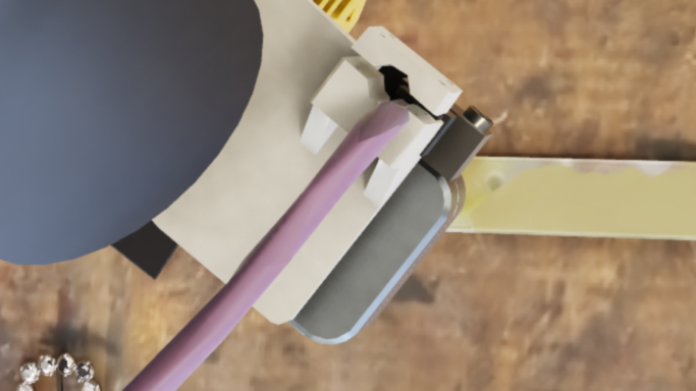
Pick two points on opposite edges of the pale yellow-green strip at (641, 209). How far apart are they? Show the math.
Real size: about 1.9 cm
Endpoints: (640, 238), (643, 160)
Size in the image = sqrt((643 - 640)^2 + (238 - 160)^2) = 78 px
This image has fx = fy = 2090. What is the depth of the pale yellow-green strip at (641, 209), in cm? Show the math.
Distance from the camera = focal length * real size / size in the image = 2090 * 1.9 / 78 = 50.9 cm
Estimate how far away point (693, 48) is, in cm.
52.5
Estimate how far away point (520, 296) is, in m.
0.533
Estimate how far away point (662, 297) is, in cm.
52.2
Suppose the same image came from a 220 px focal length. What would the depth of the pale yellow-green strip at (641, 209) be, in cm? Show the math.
Distance from the camera = focal length * real size / size in the image = 220 * 1.9 / 78 = 5.4 cm
